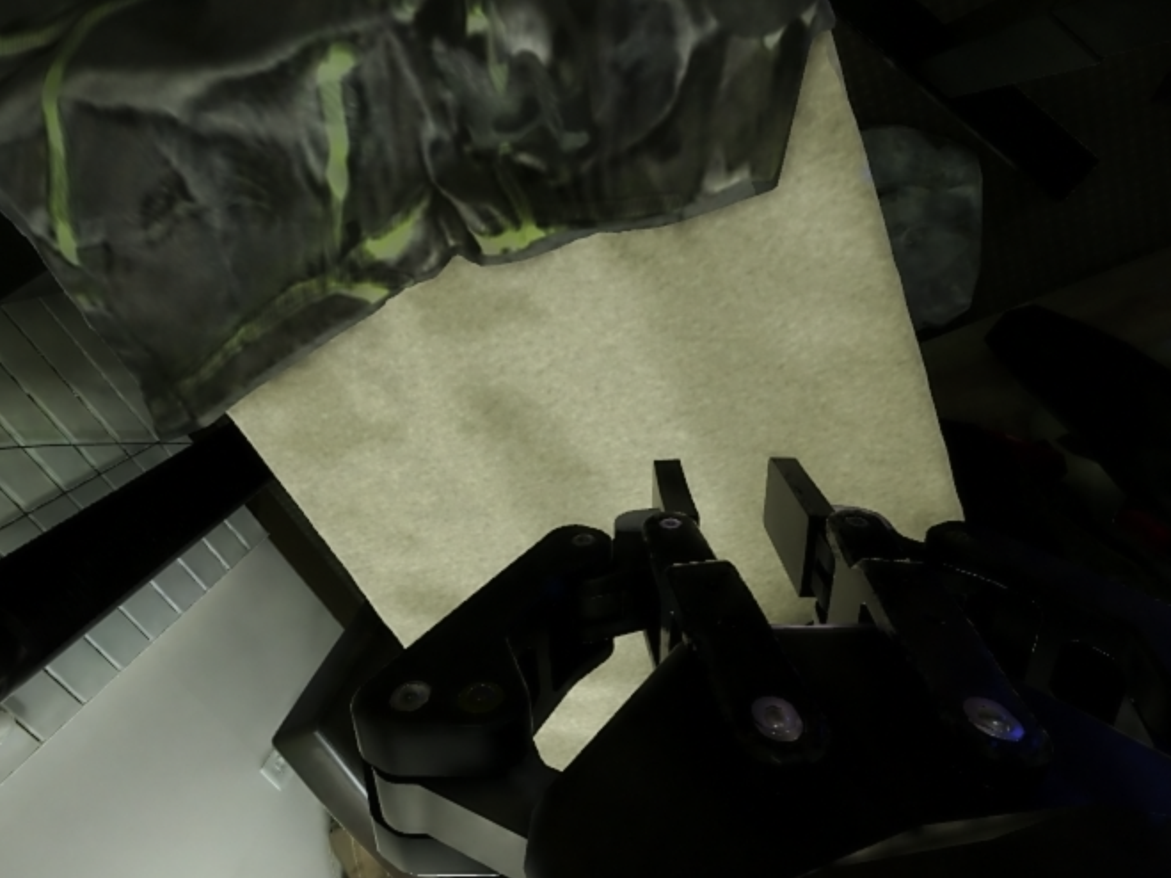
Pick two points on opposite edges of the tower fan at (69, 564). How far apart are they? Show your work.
True size ≈ 14.0 cm
Edge pixels: (44, 532), (109, 614)
Size in pixels = √((109 − 44)² + (614 − 532)²) = 105 px
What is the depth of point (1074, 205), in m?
1.163
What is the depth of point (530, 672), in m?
0.105
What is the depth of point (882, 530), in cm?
12.1
